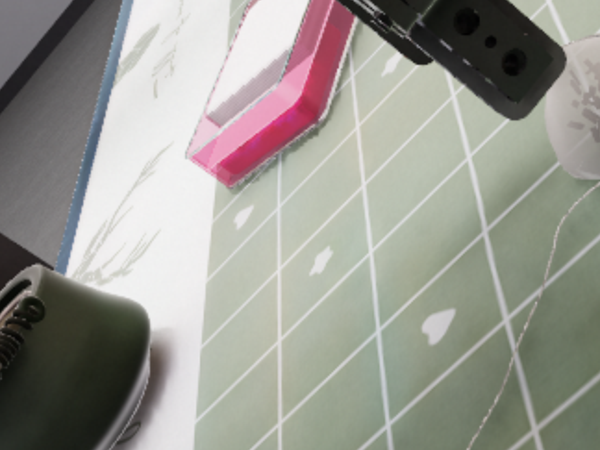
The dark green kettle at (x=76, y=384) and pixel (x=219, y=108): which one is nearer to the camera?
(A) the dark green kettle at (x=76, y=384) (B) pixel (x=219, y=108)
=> A
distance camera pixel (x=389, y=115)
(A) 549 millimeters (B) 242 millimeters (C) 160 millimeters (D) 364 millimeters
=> A
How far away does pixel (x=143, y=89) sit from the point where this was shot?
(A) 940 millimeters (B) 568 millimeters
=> A
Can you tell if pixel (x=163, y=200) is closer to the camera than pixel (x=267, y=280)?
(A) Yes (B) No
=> B
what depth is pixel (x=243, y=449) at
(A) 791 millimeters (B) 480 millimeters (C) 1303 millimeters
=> B
